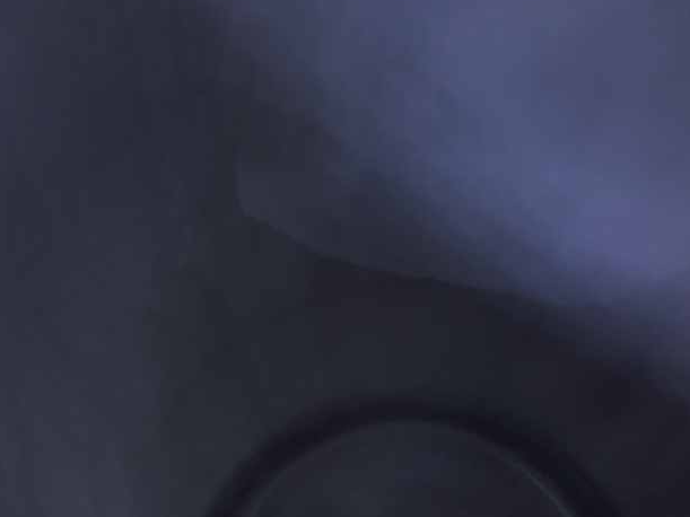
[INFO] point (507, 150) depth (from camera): 10 centimetres
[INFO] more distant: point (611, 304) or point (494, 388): point (494, 388)
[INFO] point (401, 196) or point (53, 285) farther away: point (401, 196)
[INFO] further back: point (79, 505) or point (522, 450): point (522, 450)
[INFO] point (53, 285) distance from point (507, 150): 5 centimetres
